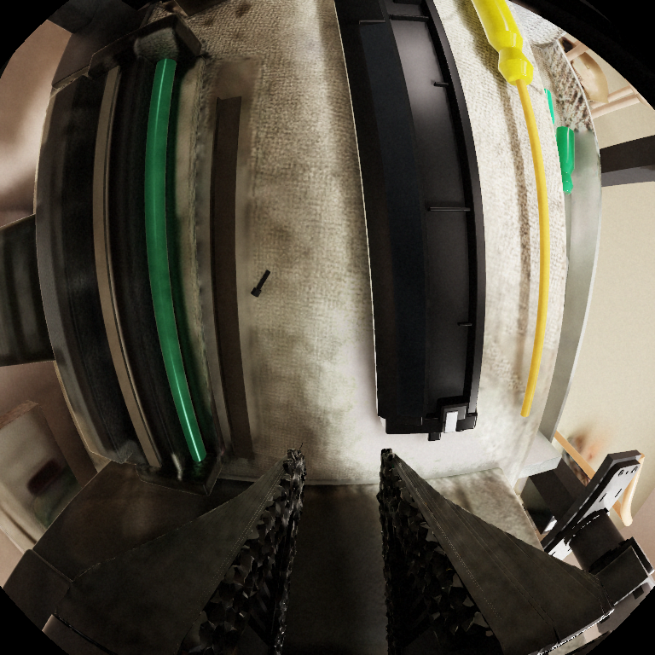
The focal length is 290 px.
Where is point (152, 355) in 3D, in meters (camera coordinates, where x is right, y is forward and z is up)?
(-0.098, 0.140, -0.015)

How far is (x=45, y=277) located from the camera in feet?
0.354

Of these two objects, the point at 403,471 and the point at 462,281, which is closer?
the point at 403,471

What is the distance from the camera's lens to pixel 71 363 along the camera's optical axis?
122mm

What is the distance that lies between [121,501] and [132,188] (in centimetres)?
21.9

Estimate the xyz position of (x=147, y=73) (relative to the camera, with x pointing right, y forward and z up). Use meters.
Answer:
(-0.103, 0.095, 0.145)

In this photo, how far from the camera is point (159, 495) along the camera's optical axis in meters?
0.166

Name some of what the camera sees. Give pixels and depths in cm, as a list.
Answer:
- yellow screwdriver (509, 62): 8.6 cm
- dark brown strip (231, 106): 12.0 cm
- long black housing (390, 72): 9.0 cm

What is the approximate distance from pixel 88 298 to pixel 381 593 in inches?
8.90

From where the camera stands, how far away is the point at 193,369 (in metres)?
0.157

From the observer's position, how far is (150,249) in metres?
0.126

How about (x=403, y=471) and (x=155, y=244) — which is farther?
(x=155, y=244)

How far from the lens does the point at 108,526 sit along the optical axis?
0.418 ft

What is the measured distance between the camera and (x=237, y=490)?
17.9 cm

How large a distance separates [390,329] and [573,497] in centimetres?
36.6

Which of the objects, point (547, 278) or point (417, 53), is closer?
point (417, 53)

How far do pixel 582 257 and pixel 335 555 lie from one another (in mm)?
338

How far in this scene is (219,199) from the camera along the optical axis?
136 millimetres
